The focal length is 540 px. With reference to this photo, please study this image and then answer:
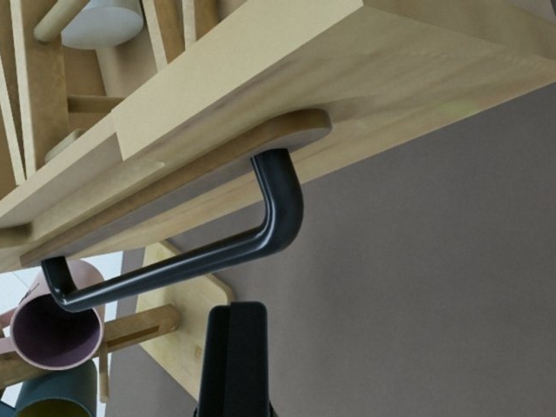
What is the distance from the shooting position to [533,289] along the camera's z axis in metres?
0.390

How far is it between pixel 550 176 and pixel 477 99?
0.209m

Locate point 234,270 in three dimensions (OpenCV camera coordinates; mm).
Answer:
(-48, 69, 599)

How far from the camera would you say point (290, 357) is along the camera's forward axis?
55.6cm

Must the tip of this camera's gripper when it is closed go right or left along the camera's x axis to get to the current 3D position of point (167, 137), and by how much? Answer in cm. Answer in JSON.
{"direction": "left", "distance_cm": 2.1}

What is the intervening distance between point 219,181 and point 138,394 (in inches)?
26.23

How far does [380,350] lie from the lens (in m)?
0.482

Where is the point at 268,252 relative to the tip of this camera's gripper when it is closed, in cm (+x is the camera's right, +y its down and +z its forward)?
(0.5, -1.1, 6.5)

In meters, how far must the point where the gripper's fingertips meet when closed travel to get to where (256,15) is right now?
0.065

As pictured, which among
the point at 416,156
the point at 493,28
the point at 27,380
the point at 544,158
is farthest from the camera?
the point at 27,380

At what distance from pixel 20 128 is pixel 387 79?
0.181 metres

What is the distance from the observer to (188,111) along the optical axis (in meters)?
0.128

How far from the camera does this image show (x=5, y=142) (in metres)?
0.336

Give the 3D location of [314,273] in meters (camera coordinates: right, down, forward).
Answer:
(0.035, 0.062, 0.523)

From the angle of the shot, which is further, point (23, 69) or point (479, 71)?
point (23, 69)

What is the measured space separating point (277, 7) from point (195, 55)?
0.086 feet

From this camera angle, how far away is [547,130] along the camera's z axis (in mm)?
372

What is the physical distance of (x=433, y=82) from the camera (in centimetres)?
15.9

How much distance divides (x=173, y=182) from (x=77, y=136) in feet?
0.215

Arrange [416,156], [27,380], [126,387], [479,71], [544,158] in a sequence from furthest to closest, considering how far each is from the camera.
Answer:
[126,387], [27,380], [416,156], [544,158], [479,71]

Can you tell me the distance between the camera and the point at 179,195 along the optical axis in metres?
0.193

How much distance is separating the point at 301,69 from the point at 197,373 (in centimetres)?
58.4

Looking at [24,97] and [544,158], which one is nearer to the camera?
[24,97]

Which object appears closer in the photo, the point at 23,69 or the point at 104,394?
the point at 23,69

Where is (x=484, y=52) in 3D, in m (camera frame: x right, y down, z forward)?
(0.053, -0.040, 0.142)

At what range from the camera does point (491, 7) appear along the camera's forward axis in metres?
0.142

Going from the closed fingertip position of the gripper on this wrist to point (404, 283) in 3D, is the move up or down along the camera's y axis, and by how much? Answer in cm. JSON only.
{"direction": "down", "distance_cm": 3.8}
